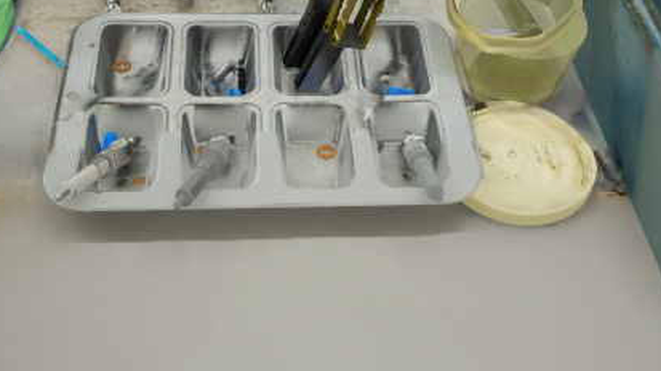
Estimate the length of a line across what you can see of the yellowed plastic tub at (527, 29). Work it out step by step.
Physical span ≈ 11.7 cm
Edge pixels: (456, 39), (585, 20)
Apparent span = √((585 - 456)² + (39 - 20)²) = 130 px
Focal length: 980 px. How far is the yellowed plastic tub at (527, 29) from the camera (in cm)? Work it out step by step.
Distance from the camera = focal length × physical span / apparent span = 980 × 11.7 / 130 = 88.2 cm
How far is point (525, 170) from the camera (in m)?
0.852
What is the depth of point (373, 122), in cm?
86.3
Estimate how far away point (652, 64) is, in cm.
81.1
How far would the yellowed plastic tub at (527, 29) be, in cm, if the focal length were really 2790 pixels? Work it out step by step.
Distance from the camera = focal length × physical span / apparent span = 2790 × 11.7 / 130 = 251.1 cm
